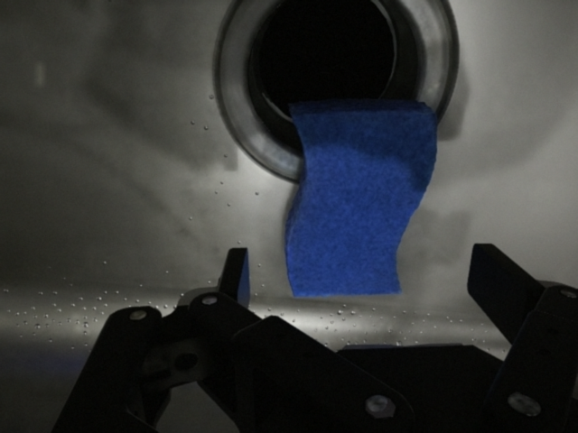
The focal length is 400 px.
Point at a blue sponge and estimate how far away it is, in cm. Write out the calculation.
Pixel: (329, 225)
Endpoints: (358, 294), (363, 98)
Size in pixels = √((363 − 358)² + (294 − 98)²) = 196 px
Physical size ≈ 11.4 cm
Distance = focal length × physical size ÷ size in pixels = 400 × 11.4 ÷ 196 = 23.3 cm
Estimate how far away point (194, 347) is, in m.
0.108
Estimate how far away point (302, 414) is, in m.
0.077
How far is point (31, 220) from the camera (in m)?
0.230
